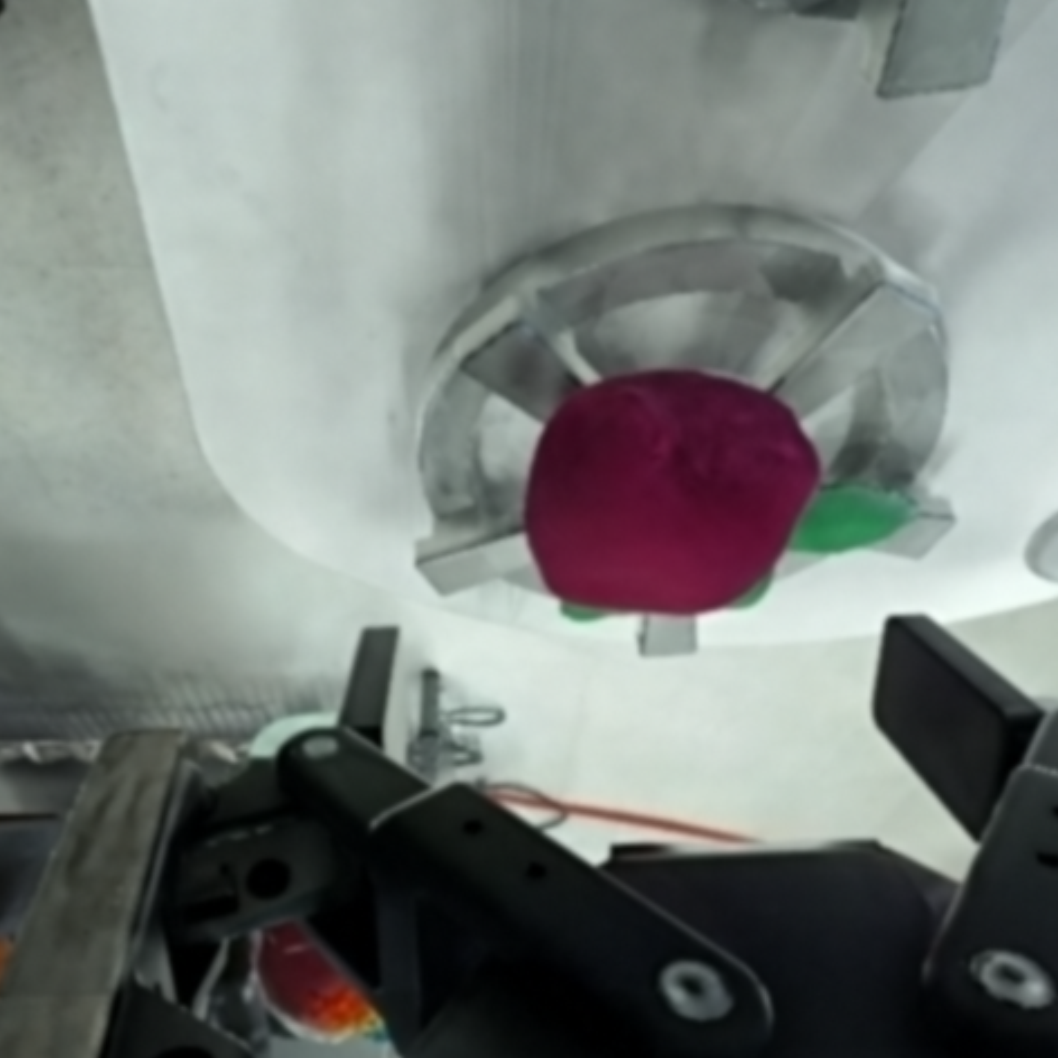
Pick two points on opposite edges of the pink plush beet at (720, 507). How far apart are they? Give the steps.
True size ≈ 4.7 cm
Edges: (711, 372), (727, 611)
Apparent size = √((727 − 711)² + (611 − 372)²) = 240 px
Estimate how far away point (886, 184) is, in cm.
18.2
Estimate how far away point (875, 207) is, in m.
0.185
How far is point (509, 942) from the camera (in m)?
0.080
